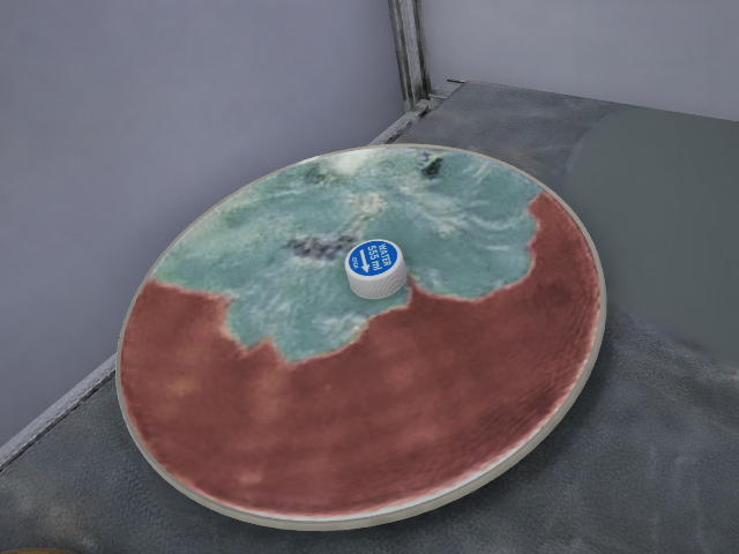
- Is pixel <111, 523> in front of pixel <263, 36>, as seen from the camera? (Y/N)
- Y
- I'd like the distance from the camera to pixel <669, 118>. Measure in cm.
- 30.7 centimetres
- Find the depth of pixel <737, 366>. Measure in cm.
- 18.8 centimetres
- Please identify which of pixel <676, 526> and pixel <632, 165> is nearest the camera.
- Pixel <676, 526>
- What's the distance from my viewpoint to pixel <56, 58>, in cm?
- 23.8 centimetres
